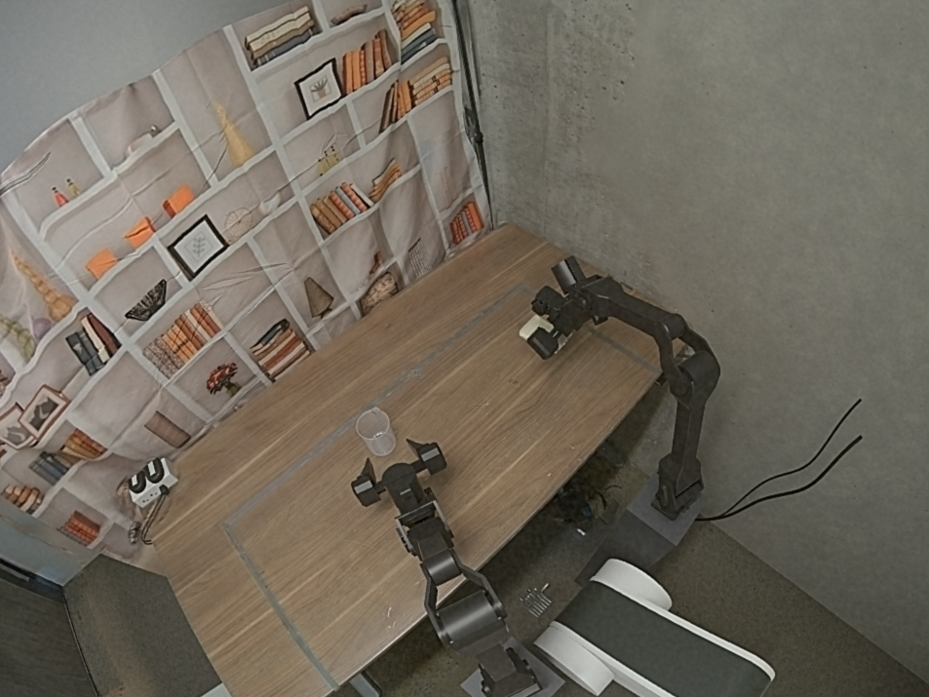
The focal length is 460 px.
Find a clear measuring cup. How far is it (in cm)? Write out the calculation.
Location: (377, 424)
Opposite edges: (366, 411), (387, 454)
Size in the image = sqrt((387 - 366)^2 + (454 - 411)^2) = 48 px
Actual size: about 11.0 cm
Depth = focal length * actual size / size in the image = 460 * 11.0 / 48 = 105.4 cm
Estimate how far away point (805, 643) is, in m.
1.238
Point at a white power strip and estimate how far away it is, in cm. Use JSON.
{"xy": [159, 483], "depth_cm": 94.9}
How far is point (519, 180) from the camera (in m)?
1.402
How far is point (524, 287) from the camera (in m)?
1.345
